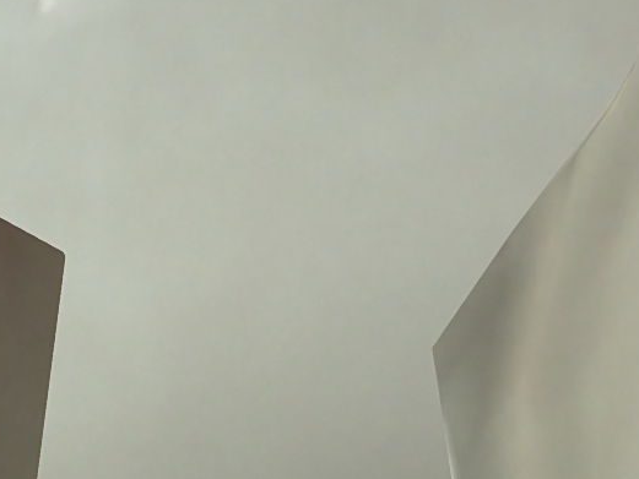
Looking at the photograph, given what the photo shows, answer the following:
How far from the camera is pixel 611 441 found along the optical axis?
8.37 inches

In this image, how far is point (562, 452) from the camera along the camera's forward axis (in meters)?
0.23

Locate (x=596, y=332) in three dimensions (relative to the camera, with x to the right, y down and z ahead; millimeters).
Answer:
(43, 14, 224)

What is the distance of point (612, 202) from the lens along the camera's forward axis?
234 mm

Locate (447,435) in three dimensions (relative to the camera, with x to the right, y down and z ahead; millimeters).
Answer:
(25, 38, 281)

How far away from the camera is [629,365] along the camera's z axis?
0.695ft

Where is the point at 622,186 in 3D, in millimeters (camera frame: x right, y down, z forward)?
(49, -8, 232)

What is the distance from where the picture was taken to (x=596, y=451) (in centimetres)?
21.6

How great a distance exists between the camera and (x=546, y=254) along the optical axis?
0.845 ft

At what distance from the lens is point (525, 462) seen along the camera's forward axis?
0.24 m

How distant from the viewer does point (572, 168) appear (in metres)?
0.26

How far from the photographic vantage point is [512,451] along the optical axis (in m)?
0.24
